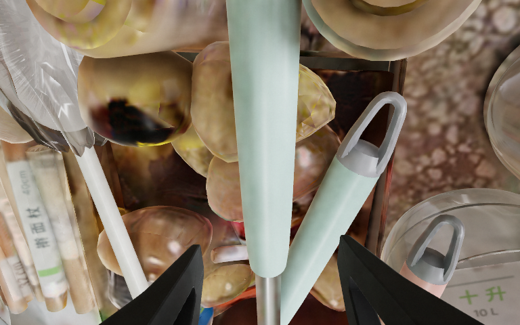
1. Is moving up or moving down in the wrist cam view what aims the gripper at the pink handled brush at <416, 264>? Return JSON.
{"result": "down"}
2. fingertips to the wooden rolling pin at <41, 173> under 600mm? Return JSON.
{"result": true}
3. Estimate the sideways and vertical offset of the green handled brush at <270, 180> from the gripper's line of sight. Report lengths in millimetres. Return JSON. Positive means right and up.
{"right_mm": 1, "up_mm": 15}
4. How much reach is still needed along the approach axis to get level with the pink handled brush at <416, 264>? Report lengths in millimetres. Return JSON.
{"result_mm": 52}
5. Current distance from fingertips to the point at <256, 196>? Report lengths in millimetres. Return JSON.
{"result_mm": 29}
